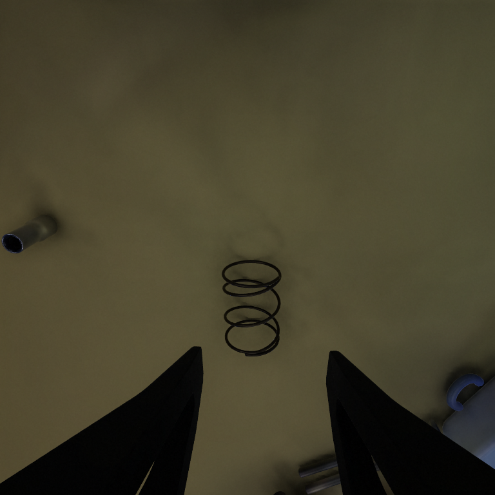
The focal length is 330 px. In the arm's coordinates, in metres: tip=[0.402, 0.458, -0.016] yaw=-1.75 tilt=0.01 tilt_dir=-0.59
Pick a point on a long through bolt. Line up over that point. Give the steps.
Long through bolt: pixel (332, 481)
Spot straight below the gripper: (264, 274)
Error right in the picture ~ 0.050 m
Error up in the picture ~ -0.156 m
Picture right, in the arm's axes = (cos(yaw), sin(yaw)) = (cos(-1.75), sin(-1.75)) = (-0.178, -0.984)
Picture up, in the arm's axes = (-sin(yaw), cos(yaw)) = (0.984, -0.178)
Move = error right * picture right + error up * picture up = 0.050 * (-0.178, -0.984) + (-0.156) * (0.984, -0.178) = (-0.162, -0.021) m
New position = tip + move = (0.402, 0.458) + (-0.162, -0.021) = (0.240, 0.437) m
Distance to move = sqrt((-0.162)**2 + (-0.021)**2) = 0.163 m
Lined up before moving (within 0.02 m)? 0.163 >= 0.02, so no
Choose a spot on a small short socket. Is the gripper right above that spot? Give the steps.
Small short socket: pixel (48, 227)
Spot straight below the gripper: (264, 274)
Error right in the picture ~ -0.104 m
Error up in the picture ~ 0.027 m
Picture right, in the arm's axes = (cos(yaw), sin(yaw)) = (cos(-1.75), sin(-1.75)) = (-0.178, -0.984)
Picture up, in the arm's axes = (-sin(yaw), cos(yaw)) = (0.984, -0.178)
Move = error right * picture right + error up * picture up = -0.104 * (-0.178, -0.984) + 0.027 * (0.984, -0.178) = (0.045, 0.098) m
New position = tip + move = (0.402, 0.458) + (0.045, 0.098) = (0.447, 0.556) m
Distance to move = sqrt(0.045**2 + 0.098**2) = 0.108 m
Lined up (within 0.02 m)? 0.108 >= 0.02, so no
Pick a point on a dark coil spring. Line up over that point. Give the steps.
Dark coil spring: pixel (277, 336)
Spot straight below the gripper: (264, 274)
Error right in the picture ~ 0.006 m
Error up in the picture ~ -0.024 m
Picture right, in the arm's axes = (cos(yaw), sin(yaw)) = (cos(-1.75), sin(-1.75)) = (-0.178, -0.984)
Picture up, in the arm's axes = (-sin(yaw), cos(yaw)) = (0.984, -0.178)
Move = error right * picture right + error up * picture up = 0.006 * (-0.178, -0.984) + (-0.024) * (0.984, -0.178) = (-0.025, -0.002) m
New position = tip + move = (0.402, 0.458) + (-0.025, -0.002) = (0.377, 0.456) m
Distance to move = sqrt((-0.025)**2 + (-0.002)**2) = 0.025 m
Lined up before moving (within 0.02 m)? 0.025 >= 0.02, so no
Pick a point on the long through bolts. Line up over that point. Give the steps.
Long through bolts: pixel (332, 461)
Spot straight below the gripper: (264, 274)
Error right in the picture ~ 0.048 m
Error up in the picture ~ -0.136 m
Picture right, in the arm's axes = (cos(yaw), sin(yaw)) = (cos(-1.75), sin(-1.75)) = (-0.178, -0.984)
Picture up, in the arm's axes = (-sin(yaw), cos(yaw)) = (0.984, -0.178)
Move = error right * picture right + error up * picture up = 0.048 * (-0.178, -0.984) + (-0.136) * (0.984, -0.178) = (-0.142, -0.023) m
New position = tip + move = (0.402, 0.458) + (-0.142, -0.023) = (0.260, 0.435) m
Distance to move = sqrt((-0.142)**2 + (-0.023)**2) = 0.144 m
Lined up before moving (within 0.02 m)? 0.144 >= 0.02, so no
